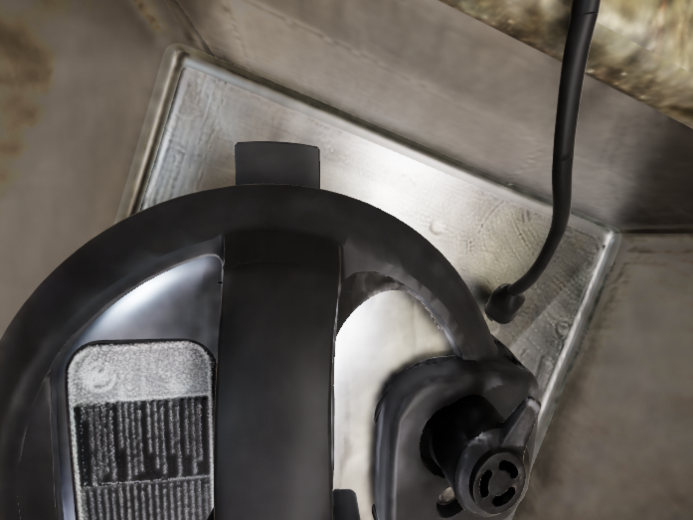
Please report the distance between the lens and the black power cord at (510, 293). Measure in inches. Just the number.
9.2

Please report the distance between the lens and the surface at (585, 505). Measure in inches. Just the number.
9.5

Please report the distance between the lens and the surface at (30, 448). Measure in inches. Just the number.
3.9

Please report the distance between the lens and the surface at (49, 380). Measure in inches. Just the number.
3.9

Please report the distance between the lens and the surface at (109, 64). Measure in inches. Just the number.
6.4

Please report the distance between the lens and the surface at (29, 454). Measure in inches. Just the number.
3.9

